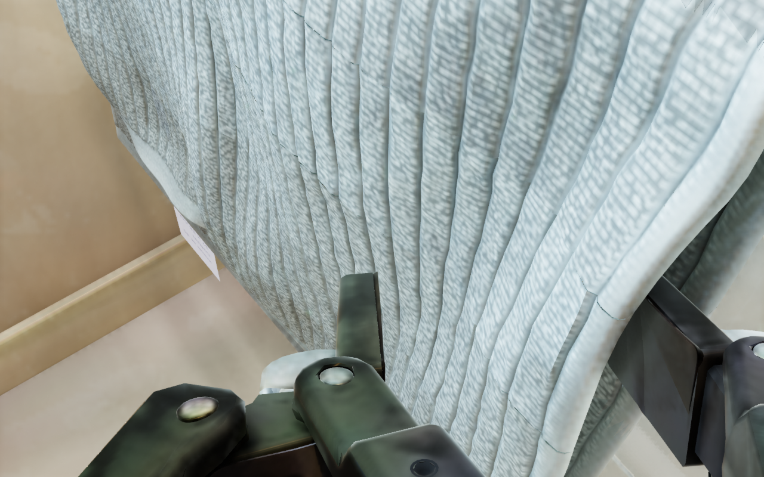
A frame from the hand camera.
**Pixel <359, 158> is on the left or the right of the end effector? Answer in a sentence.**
In the photo, pixel <359, 158> is found to the left of the gripper.

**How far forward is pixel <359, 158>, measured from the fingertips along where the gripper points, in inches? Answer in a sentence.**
In the gripper's forward direction, the gap from the tips to pixel <359, 158> measures 1.9 in.

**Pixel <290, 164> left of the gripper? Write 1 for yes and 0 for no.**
1

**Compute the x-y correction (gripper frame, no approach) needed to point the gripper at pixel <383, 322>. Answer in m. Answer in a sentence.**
The alignment correction needed for pixel <383, 322> in the tool frame is 0.015 m left and 0.054 m down.

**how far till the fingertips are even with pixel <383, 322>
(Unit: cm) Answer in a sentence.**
The remaining forward travel before the fingers are even with pixel <383, 322> is 10.6 cm.

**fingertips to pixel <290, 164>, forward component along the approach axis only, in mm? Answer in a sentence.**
The fingertips would come level with pixel <290, 164> after a forward move of 87 mm.

